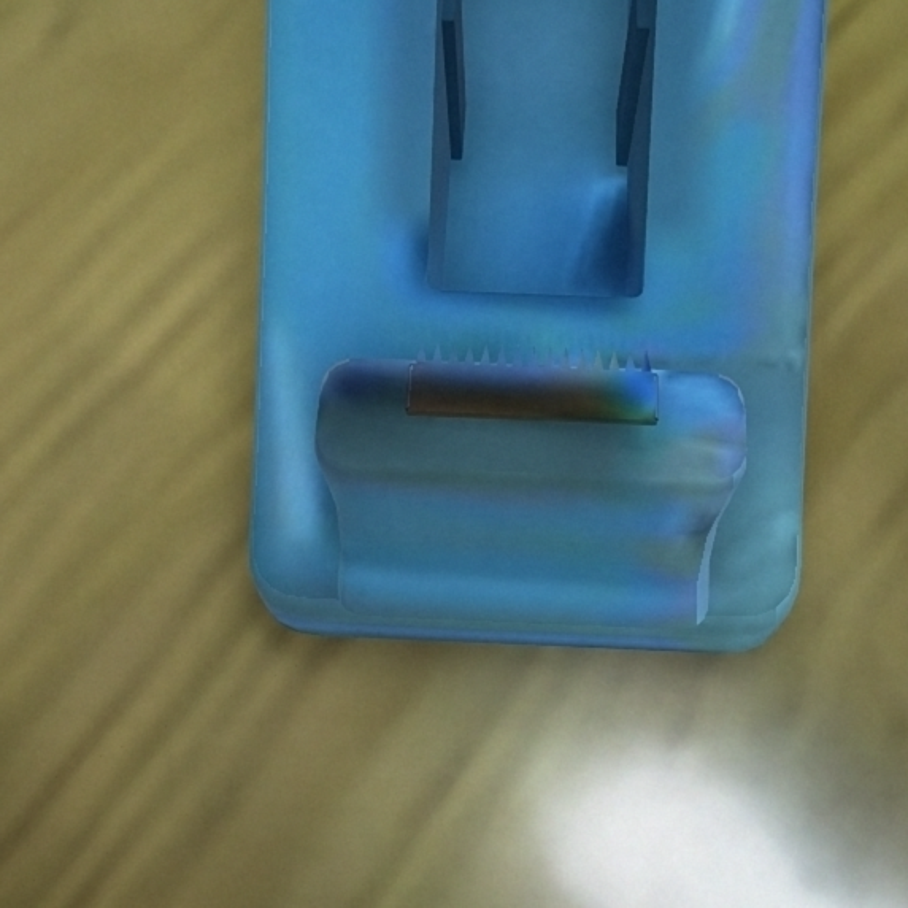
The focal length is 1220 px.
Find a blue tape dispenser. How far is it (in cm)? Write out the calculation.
Position in the image: (488, 332)
Edge pixels: (260, 256), (812, 274)
Apparent size = √((812 - 260)² + (274 - 256)²) = 552 px
Actual size ≈ 5.2 cm
Distance from the camera = focal length × actual size / apparent size = 1220 × 5.2 / 552 = 11.5 cm
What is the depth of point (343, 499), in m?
0.095
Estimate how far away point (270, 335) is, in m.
0.116
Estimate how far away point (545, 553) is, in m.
0.104
